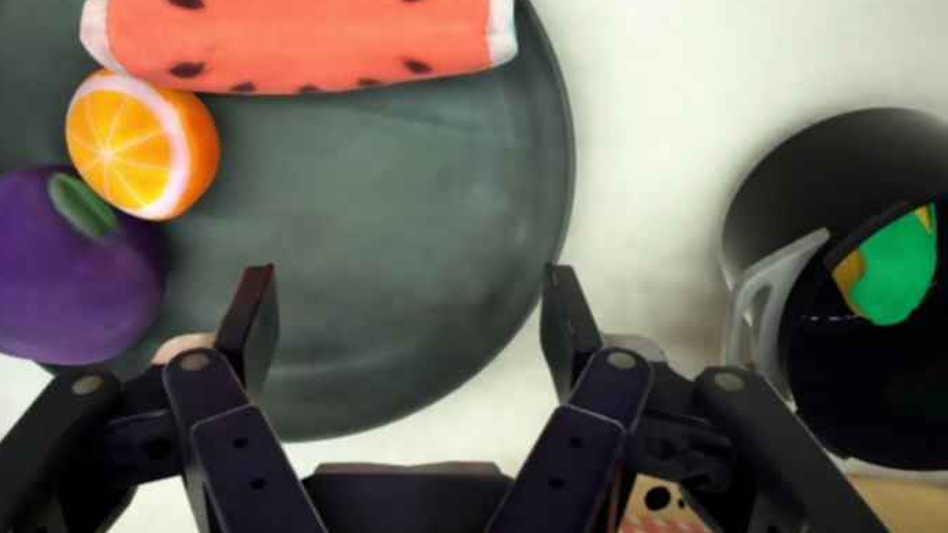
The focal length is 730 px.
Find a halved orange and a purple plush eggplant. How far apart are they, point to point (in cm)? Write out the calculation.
Halved orange: pixel (147, 168), depth ≈ 25.3 cm
Purple plush eggplant: pixel (54, 247), depth ≈ 25.5 cm
Difference in the image plane ≈ 4.3 cm
Depth difference = 25.5 - 25.3 = 0.2 cm
Total distance = √(difference in the image plane² + depth difference²) = √(4.3² + 0.2²) = 4.3 cm
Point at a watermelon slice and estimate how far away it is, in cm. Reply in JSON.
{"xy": [325, 0], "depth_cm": 22.4}
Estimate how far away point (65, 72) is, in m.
0.28
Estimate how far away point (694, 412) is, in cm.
13.3
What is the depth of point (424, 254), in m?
0.31
